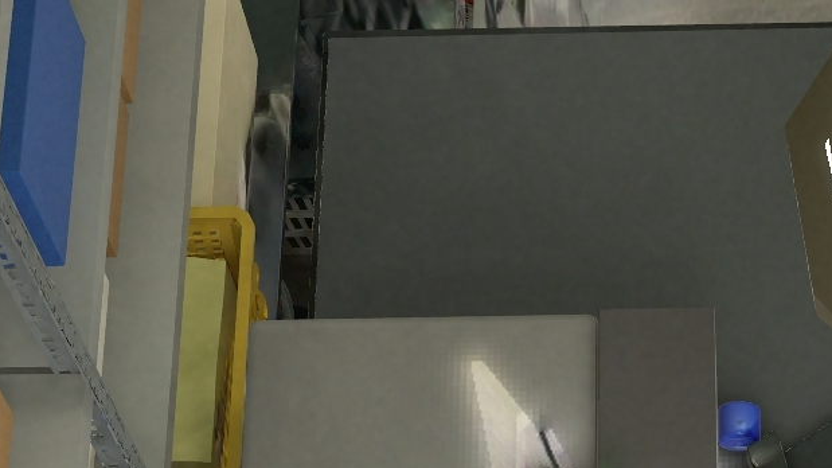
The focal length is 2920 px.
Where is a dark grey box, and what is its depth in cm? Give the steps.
Location: (661, 404)
Edges: (598, 453), (717, 451)
Size in pixels = √((717 - 598)² + (453 - 451)²) = 119 px
Actual size ≈ 11.8 cm
Depth = focal length × actual size / size in pixels = 2920 × 11.8 / 119 = 289.5 cm
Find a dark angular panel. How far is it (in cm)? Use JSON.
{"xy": [825, 452], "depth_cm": 312.0}
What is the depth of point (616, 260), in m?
3.250
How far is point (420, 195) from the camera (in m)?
3.302
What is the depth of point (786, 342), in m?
3.193
